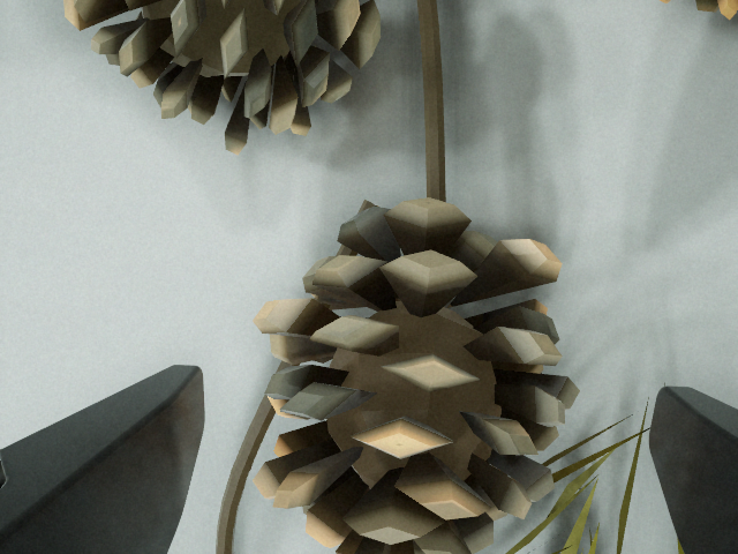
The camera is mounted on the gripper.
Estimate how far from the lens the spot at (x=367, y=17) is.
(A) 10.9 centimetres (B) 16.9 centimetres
A
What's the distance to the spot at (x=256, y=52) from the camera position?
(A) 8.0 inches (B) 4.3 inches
B
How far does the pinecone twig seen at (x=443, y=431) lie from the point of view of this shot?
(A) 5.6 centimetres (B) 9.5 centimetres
B
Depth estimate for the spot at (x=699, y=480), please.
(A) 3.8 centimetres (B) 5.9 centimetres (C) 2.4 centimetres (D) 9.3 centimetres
D
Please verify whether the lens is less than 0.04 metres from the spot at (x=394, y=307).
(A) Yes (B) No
B
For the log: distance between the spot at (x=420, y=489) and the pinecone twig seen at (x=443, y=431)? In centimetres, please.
1.2 centimetres.
